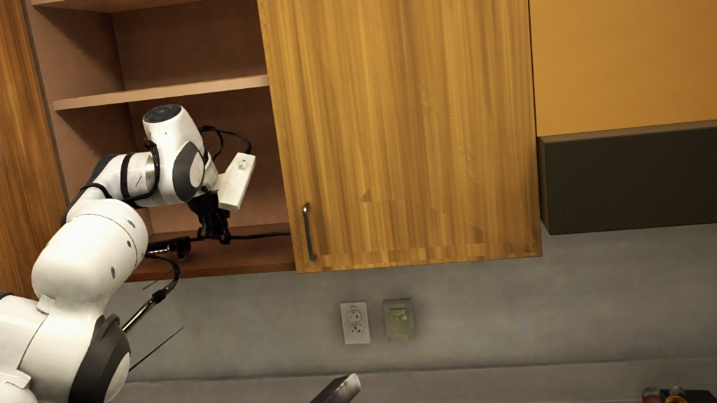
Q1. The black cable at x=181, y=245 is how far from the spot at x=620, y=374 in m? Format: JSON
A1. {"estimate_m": 1.08}

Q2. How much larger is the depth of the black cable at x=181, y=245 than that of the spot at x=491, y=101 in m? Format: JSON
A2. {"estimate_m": 0.23}

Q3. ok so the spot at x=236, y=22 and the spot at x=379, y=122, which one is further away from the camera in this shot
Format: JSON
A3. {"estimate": "spot at x=236, y=22"}

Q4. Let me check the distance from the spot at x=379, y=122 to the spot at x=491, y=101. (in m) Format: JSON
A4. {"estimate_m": 0.20}

